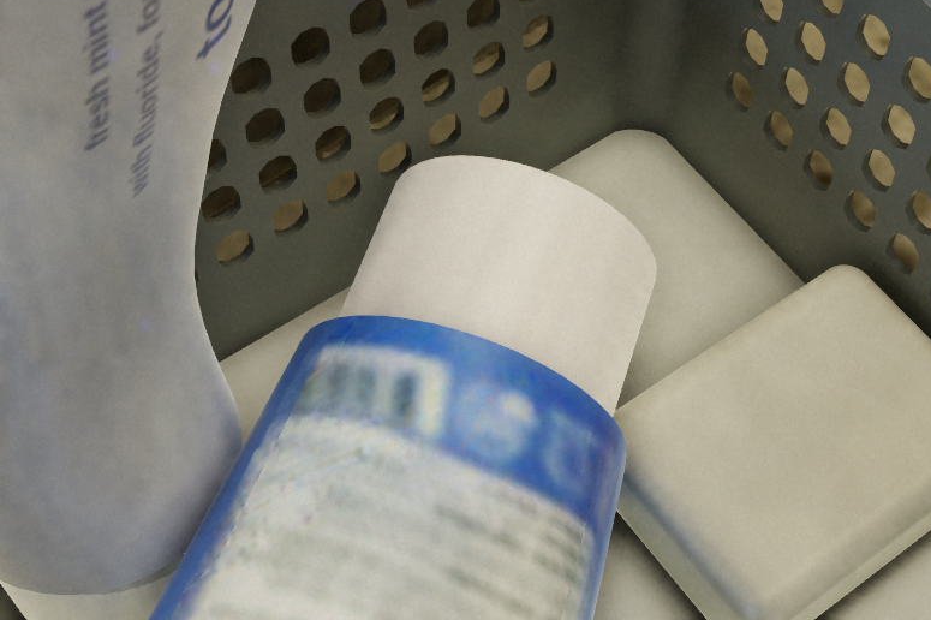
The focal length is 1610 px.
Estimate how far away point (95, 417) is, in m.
0.16
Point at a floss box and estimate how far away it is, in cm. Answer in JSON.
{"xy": [858, 463], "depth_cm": 20.4}
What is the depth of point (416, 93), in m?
0.22
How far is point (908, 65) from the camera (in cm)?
20.2
